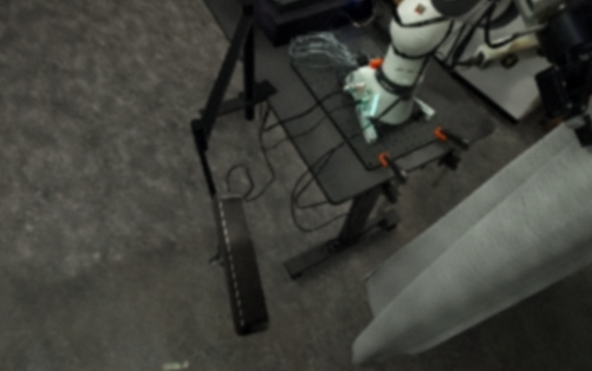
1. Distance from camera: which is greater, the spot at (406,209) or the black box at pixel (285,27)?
Of the spot at (406,209) and the black box at pixel (285,27), the one with the larger depth is the spot at (406,209).
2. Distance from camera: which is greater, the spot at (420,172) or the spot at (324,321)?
Of the spot at (420,172) and the spot at (324,321), the one with the larger depth is the spot at (420,172).
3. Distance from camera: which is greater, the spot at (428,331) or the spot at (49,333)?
Of the spot at (428,331) and the spot at (49,333), the one with the larger depth is the spot at (49,333).
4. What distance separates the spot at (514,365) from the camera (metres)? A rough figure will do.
The spot at (514,365) is at a depth of 1.7 metres.
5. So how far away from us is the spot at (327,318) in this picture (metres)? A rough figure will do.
From the lens, the spot at (327,318) is about 1.8 metres away.
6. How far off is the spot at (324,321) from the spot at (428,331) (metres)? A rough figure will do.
The segment joining the spot at (428,331) and the spot at (324,321) has a length of 0.7 metres.
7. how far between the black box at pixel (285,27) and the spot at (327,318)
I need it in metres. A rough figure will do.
The distance separating the black box at pixel (285,27) and the spot at (327,318) is roughly 1.2 metres.
